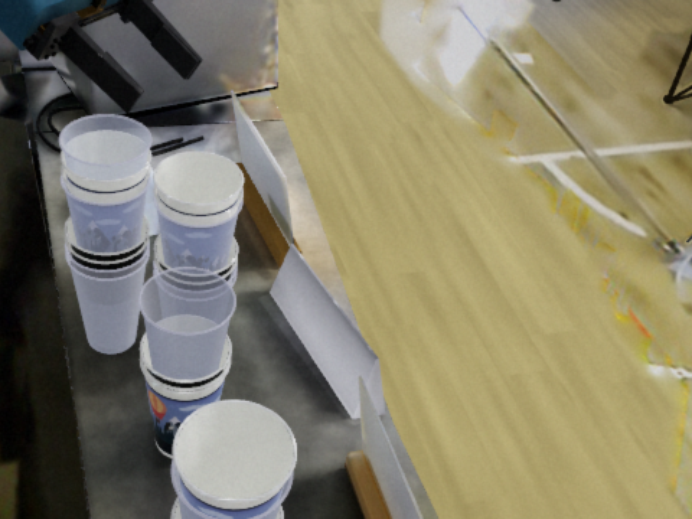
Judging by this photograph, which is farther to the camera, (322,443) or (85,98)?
(85,98)

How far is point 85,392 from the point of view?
38.73 inches

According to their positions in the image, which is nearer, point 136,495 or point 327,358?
point 136,495

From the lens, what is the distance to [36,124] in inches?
53.20

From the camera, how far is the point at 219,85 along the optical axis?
1457mm

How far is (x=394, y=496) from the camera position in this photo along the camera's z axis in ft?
2.745

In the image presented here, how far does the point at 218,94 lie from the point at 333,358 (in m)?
0.614

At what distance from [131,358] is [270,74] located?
653 millimetres

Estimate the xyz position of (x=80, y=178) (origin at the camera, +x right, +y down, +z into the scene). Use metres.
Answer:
(-0.261, -0.080, 0.850)

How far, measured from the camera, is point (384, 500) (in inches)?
35.32

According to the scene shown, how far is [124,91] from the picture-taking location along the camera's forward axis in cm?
64.4

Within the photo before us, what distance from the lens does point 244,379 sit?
3.388ft

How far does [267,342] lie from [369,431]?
0.250m

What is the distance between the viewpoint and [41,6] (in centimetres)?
61.0

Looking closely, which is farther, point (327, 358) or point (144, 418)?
point (327, 358)

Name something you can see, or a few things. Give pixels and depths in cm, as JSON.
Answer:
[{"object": "white folded sign", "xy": [326, 332], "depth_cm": 105.1}]

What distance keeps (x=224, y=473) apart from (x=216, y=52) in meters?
0.871

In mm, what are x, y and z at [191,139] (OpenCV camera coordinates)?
(-247, -192, 1391)
